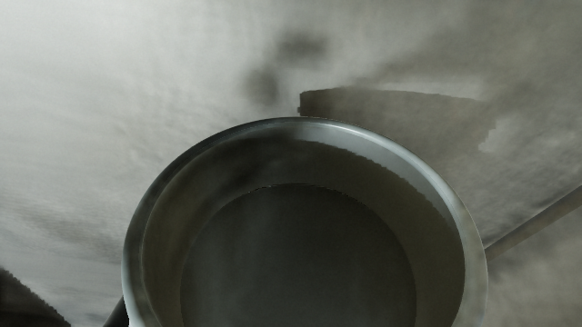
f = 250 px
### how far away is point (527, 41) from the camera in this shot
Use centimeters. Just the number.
7.2

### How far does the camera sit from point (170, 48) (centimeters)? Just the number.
7.6

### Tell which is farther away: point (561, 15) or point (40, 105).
point (40, 105)

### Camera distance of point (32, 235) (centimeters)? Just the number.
15.2

